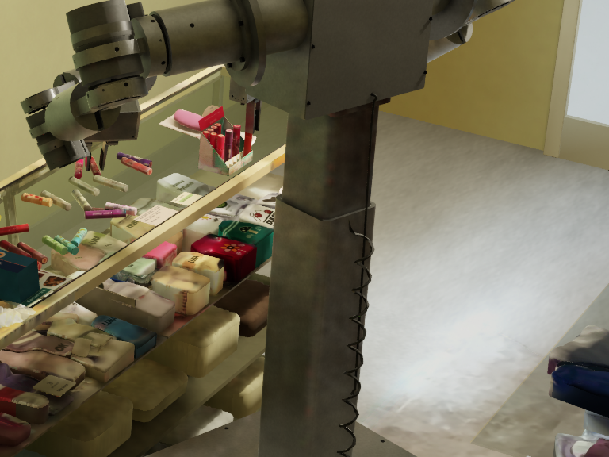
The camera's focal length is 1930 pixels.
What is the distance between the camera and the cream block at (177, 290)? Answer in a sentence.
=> From the lens, the cream block at (177, 290) is about 4.23 m away.
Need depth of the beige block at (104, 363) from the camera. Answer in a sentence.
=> The beige block at (104, 363) has a depth from the camera of 3.94 m.
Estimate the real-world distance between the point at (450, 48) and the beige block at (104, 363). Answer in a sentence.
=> From the point at (450, 48) to the beige block at (104, 363) it is 1.01 m.
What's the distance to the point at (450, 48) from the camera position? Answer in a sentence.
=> The camera sees the point at (450, 48) at a depth of 4.17 m.
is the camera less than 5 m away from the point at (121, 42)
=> Yep.
